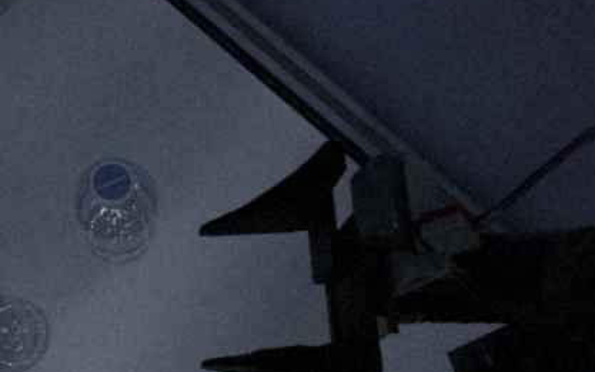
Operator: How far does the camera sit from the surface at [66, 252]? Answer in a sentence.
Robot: It's about 63.1 cm away.
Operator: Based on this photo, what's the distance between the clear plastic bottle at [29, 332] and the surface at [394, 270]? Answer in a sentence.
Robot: It's about 27.4 cm.
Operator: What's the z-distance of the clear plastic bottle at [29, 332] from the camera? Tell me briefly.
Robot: Around 49.0 cm.
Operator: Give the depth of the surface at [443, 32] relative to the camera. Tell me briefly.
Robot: Somewhere near 58.4 cm.
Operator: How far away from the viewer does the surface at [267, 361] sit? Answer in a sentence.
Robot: It's roughly 41.0 cm from the lens.
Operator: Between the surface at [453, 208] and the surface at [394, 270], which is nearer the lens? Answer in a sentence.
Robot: The surface at [453, 208] is nearer.
